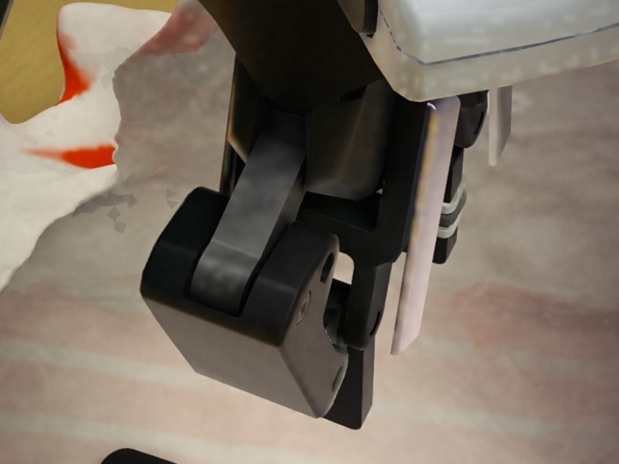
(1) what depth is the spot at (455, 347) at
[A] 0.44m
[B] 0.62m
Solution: [B]
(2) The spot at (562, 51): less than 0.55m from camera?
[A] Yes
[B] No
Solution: [A]
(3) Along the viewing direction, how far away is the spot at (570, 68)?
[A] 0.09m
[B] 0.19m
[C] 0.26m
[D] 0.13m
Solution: [C]
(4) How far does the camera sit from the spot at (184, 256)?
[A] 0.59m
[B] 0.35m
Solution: [B]
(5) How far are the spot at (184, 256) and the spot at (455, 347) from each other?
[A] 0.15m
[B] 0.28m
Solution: [B]
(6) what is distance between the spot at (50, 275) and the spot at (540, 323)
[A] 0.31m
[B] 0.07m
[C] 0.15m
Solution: [C]
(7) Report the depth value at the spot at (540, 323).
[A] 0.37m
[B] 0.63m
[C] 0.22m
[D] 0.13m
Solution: [B]
